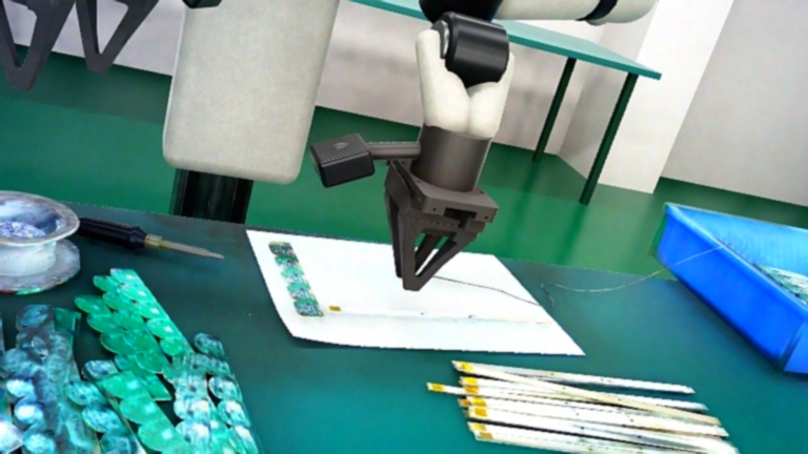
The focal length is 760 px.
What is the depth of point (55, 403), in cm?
43.3
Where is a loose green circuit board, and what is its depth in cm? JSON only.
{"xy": [216, 420], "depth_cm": 48.7}
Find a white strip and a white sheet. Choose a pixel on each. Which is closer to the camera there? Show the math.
White strip: at (557, 387), depth ≈ 63.1 cm
White sheet: at (369, 264), depth ≈ 77.0 cm
Comparison: 63.1 < 77.0
Answer: white strip
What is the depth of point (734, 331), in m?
0.881
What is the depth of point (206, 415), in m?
0.486
